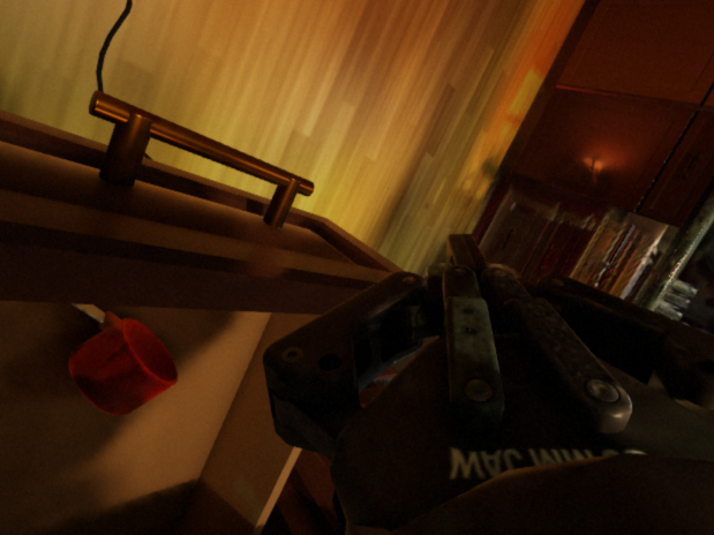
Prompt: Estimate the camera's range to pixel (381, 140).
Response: Approximately 123.6 cm.

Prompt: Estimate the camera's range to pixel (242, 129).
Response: Approximately 96.3 cm.

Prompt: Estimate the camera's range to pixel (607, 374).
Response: Approximately 7.0 cm.

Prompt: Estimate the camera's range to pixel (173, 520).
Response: Approximately 38.1 cm.

